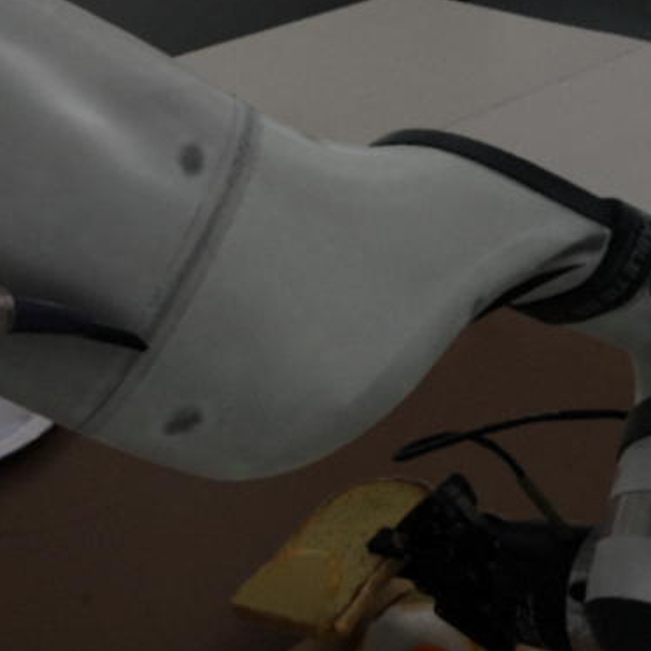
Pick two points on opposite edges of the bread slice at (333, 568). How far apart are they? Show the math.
True size ~ 15.0 cm
Edges: (276, 629), (419, 479)
Size in pixels = sqrt((419 - 276)**2 + (629 - 479)**2) = 207 px
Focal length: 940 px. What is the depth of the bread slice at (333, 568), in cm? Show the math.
Distance = focal length * true size / size in pixels = 940 * 15.0 / 207 = 68.1 cm
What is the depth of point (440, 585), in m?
0.601
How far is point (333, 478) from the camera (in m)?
0.868
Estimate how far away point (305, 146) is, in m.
0.269
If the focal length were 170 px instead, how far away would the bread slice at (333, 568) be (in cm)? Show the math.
Distance = focal length * true size / size in pixels = 170 * 15.0 / 207 = 12.3 cm
